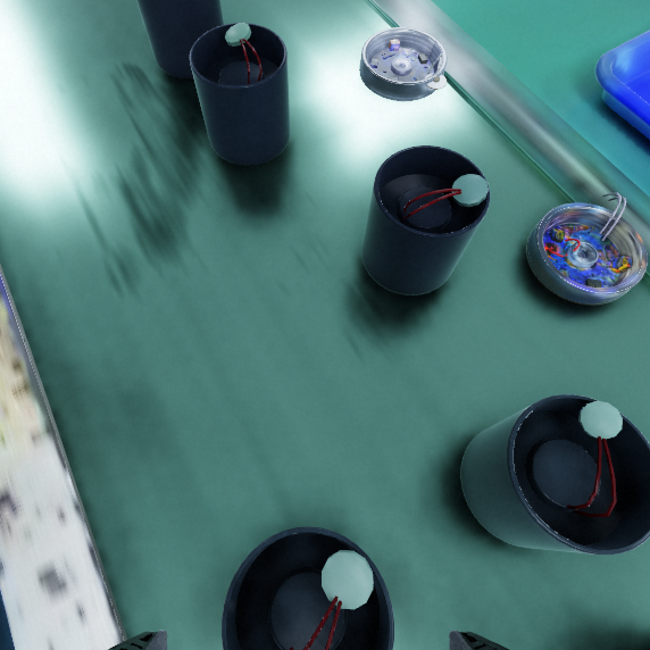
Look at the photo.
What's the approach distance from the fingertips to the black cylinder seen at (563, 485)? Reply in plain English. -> In the gripper's forward direction, the gap from the tips to the black cylinder seen at (563, 485) measures 5.3 cm.
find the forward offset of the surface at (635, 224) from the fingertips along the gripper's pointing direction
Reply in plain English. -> The surface at (635, 224) lies ahead of the gripper tips, along the gripper axis, by 17.3 cm.
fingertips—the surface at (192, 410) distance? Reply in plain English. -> The straight-line distance between the gripper tips and the surface at (192, 410) is 14.4 cm.
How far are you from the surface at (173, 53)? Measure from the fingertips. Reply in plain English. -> The gap between the jaw tips and the surface at (173, 53) is about 38.5 cm.
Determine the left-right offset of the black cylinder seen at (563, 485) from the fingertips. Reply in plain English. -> The left/right displacement of the black cylinder seen at (563, 485) relative to the tool tip is 11.1 cm right.
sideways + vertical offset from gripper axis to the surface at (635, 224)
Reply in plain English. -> The end effector points straight at the surface at (635, 224) after shifting 22.6 cm right and 15.3 cm up.
